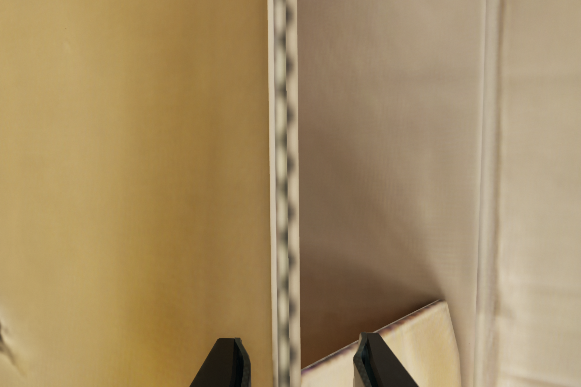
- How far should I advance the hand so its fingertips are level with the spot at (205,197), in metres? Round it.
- Around 0.05 m forward.
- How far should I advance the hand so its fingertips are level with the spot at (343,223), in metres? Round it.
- Around 0.14 m forward.
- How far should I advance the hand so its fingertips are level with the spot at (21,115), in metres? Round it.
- Around 0.10 m forward.
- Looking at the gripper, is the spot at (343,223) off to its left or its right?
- Pretty sure it's right.
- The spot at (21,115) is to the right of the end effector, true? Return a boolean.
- False
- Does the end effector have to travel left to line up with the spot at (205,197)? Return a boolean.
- True
